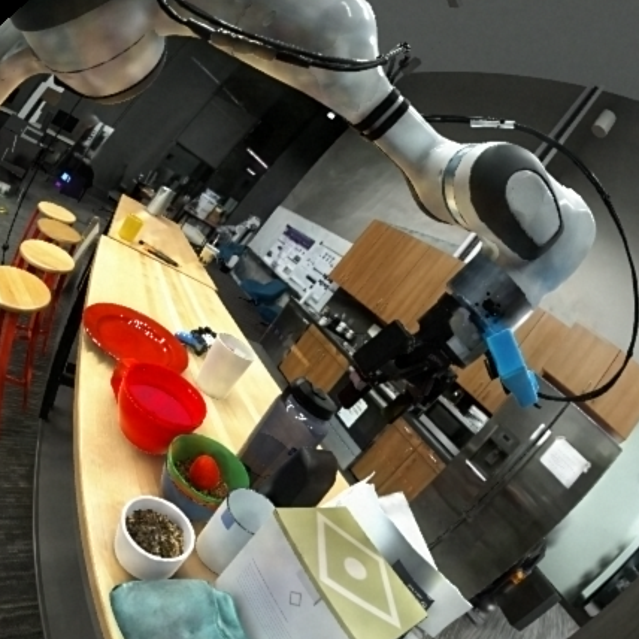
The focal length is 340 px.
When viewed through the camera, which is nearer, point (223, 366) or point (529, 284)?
point (529, 284)

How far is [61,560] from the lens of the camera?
76.1 centimetres

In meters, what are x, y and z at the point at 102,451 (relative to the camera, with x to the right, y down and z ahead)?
(-0.292, 0.159, 0.361)

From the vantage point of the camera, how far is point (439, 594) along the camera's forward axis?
351 mm

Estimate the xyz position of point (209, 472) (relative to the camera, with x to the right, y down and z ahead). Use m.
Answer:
(-0.144, 0.189, 0.385)

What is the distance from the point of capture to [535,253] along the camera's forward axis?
0.855 ft

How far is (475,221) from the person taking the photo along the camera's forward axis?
0.271 meters

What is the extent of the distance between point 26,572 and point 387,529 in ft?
4.129

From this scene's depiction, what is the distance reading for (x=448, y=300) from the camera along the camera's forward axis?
1.058 ft

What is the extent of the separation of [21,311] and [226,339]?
0.888 meters

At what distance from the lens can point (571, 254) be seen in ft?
0.885

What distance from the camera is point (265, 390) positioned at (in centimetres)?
91.1

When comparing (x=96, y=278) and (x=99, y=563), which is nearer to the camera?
(x=99, y=563)

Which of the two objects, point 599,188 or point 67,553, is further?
point 67,553

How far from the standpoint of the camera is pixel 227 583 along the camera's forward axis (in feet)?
0.879

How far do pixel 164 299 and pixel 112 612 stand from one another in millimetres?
944

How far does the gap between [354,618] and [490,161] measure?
0.383 meters
